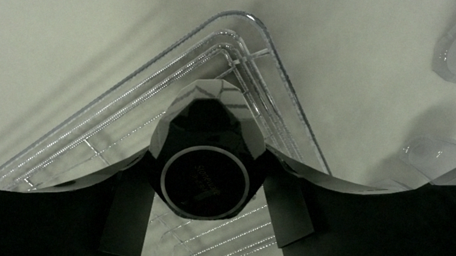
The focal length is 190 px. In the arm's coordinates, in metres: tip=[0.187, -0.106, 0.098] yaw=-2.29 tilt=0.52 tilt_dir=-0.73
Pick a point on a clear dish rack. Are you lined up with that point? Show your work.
Clear dish rack: pixel (108, 120)
Going straight down, the gripper lands at: (210, 105)
Gap right in the image ~ -0.098 m
Gap up in the image ~ 0.002 m
Image right, in the arm's axes = (cos(yaw), sin(yaw)) = (cos(-2.29), sin(-2.29)) = (-0.659, -0.752)
Image up, in the arm's axes = (-sin(yaw), cos(yaw)) = (0.752, -0.659)
Move = gap right * image right + gap up * image up = -0.098 * (-0.659, -0.752) + 0.002 * (0.752, -0.659) = (0.066, 0.072) m
Goal = tip + move = (0.187, -0.106) + (0.066, 0.072) = (0.253, -0.034) m
Length of the move = sqrt(0.066**2 + 0.072**2) = 0.098 m
Lined up (within 0.02 m)? 0.098 >= 0.02, so no
